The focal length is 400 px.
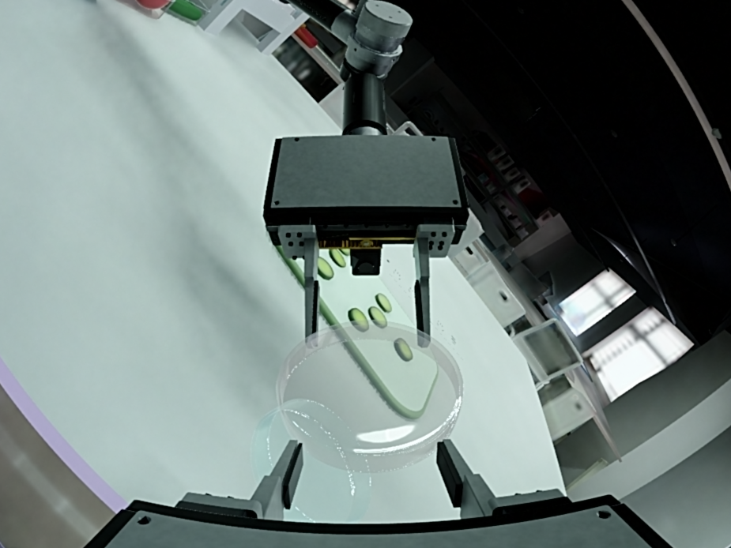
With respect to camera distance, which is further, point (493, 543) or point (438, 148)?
point (438, 148)

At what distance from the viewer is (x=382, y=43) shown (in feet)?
1.138

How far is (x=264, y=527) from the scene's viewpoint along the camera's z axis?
9.4 cm

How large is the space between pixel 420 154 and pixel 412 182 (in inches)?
1.24

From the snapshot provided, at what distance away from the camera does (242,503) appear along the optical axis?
0.358 feet

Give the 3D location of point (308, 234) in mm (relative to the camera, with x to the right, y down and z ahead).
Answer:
(-41, -29, 285)

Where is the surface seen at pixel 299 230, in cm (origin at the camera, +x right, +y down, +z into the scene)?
(-4.7, -3.1, 28.3)

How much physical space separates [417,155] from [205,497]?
282 mm

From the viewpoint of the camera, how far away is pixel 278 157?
31.2 centimetres

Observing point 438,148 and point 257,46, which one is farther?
point 257,46

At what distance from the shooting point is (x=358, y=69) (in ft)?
1.258

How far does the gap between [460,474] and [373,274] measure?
0.207 meters

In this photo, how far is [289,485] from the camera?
0.147 meters

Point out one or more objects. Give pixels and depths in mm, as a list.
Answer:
- clear round shallow dish [360, 373]: 222 mm

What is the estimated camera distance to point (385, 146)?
1.045 feet

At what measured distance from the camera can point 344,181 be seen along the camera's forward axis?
0.985 feet

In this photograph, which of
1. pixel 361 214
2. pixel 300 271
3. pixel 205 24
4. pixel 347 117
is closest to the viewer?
pixel 361 214
